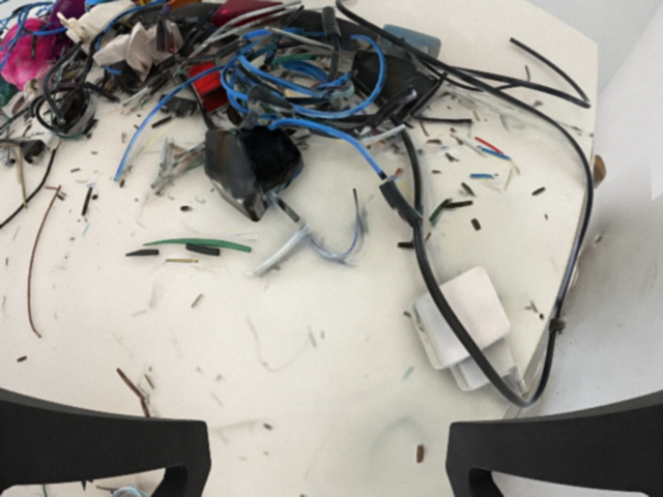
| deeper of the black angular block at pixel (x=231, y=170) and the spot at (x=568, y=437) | black angular block at pixel (x=231, y=170) |
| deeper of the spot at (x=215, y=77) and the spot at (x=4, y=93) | spot at (x=4, y=93) |
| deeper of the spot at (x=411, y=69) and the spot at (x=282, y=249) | spot at (x=411, y=69) |
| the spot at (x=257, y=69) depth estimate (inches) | 6.5 |
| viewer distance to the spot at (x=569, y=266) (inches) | 7.2 |
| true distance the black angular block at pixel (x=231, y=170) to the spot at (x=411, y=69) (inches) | 5.8 |
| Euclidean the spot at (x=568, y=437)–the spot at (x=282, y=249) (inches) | 5.9 |
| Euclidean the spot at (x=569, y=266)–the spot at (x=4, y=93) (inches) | 26.8 |
